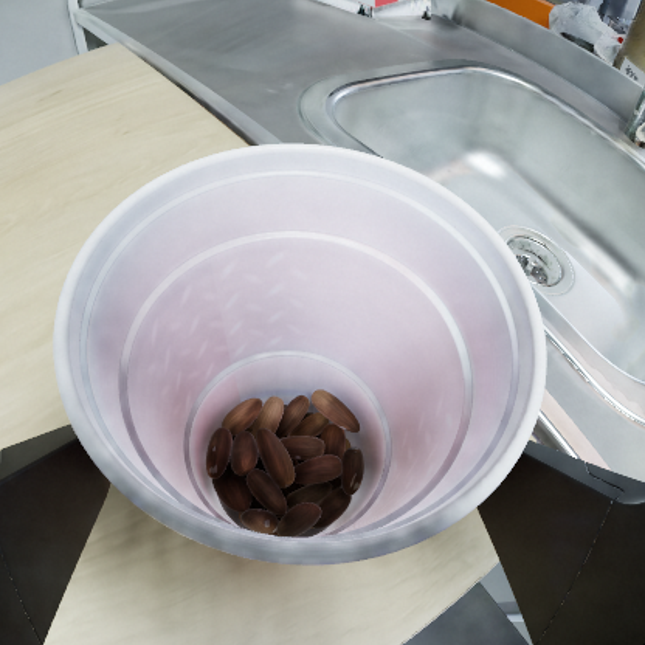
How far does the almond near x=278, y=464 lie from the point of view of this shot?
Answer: 15.1 cm
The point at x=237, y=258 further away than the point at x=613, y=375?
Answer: Nope
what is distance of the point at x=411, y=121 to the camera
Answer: 51.0 cm
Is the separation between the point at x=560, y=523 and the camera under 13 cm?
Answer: Yep
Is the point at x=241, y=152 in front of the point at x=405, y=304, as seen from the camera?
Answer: Yep
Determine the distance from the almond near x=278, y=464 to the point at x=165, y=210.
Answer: 9.5 cm
